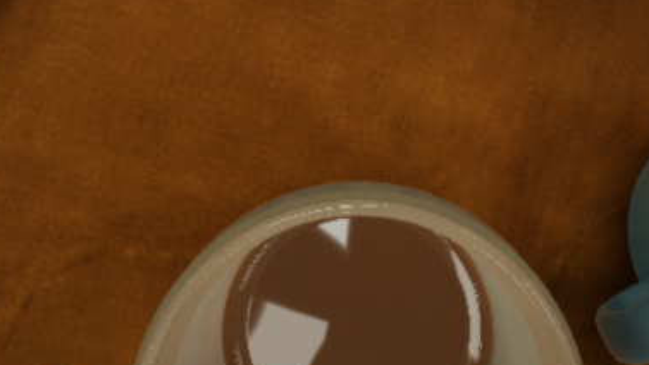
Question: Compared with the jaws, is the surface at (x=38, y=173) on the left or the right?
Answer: left

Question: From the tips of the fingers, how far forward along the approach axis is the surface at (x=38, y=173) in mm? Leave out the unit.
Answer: 98

